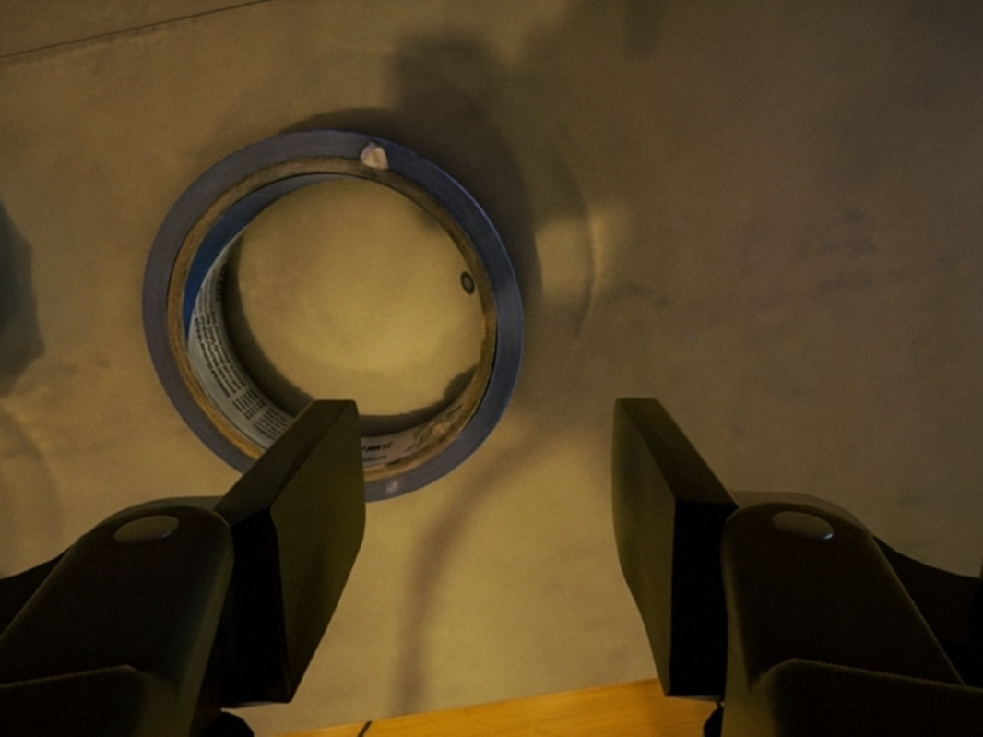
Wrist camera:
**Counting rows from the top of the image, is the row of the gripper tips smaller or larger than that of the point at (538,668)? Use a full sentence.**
The row number is smaller for the gripper tips.

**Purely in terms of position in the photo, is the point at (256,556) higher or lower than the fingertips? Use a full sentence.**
The point at (256,556) is lower in the photo.

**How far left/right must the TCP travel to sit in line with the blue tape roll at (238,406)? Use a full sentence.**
The horizontal offset in the image from the tool tip to the blue tape roll at (238,406) is 0.070 m to the left.

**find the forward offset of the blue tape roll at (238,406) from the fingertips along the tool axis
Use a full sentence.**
Looking down the gripper's axis, the fingertips are behind the blue tape roll at (238,406) by 0.076 m.

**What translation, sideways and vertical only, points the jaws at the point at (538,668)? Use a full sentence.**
Before approaching the point at (538,668), the arm must first move 0.014 m to the right and 0.113 m down.

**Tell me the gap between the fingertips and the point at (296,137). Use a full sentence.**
The distance from the fingertips to the point at (296,137) is 0.097 m.

